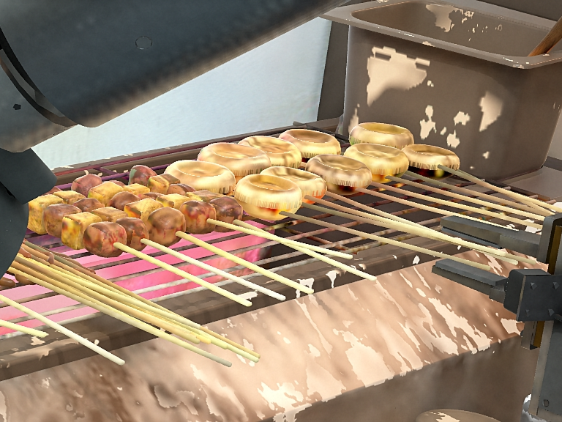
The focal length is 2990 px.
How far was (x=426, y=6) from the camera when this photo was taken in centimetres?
226.7

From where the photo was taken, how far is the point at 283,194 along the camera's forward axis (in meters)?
1.888

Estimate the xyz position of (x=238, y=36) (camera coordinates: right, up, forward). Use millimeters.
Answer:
(-14, 57, 989)

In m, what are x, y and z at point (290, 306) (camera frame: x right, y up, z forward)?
(0.006, -0.058, 1.812)

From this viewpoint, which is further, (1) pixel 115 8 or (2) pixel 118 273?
(2) pixel 118 273

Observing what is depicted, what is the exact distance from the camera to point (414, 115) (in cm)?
215.0

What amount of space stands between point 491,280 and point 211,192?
0.214 meters

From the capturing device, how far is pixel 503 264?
200.9 cm

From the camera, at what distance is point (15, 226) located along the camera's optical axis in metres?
1.080

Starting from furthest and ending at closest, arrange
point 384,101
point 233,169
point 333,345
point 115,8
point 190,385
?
point 384,101, point 233,169, point 333,345, point 190,385, point 115,8

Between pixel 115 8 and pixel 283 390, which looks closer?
pixel 115 8

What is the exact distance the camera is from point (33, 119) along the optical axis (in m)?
1.011

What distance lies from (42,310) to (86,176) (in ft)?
0.597

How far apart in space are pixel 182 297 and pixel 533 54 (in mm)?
483

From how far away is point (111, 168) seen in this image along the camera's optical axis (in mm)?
2024

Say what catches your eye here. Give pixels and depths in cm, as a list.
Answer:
- round food skewer (244, 155): 197.7 cm

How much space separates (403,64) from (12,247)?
1.089 meters

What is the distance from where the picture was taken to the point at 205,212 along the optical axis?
6.002ft
